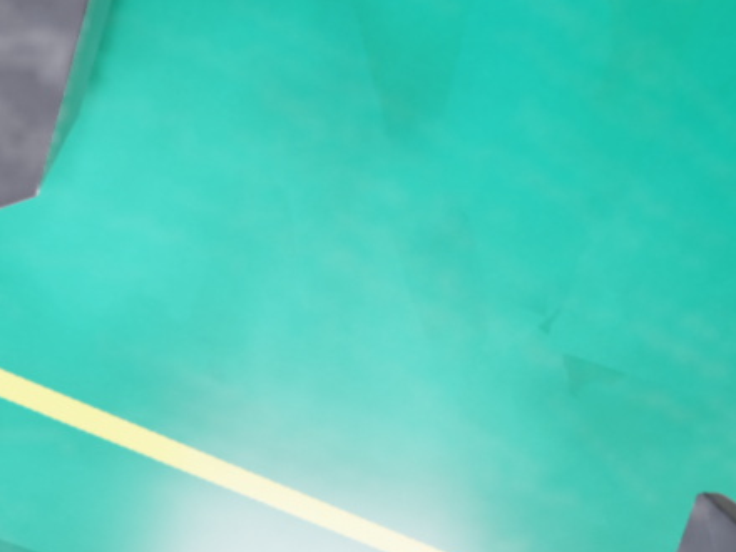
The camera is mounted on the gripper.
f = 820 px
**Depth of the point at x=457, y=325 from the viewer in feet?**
approx. 5.1 feet

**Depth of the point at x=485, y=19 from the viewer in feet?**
approx. 3.8 feet

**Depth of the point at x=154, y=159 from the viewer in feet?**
approx. 4.2 feet

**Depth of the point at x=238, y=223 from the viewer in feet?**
approx. 4.5 feet

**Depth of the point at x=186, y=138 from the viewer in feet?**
approx. 4.2 feet

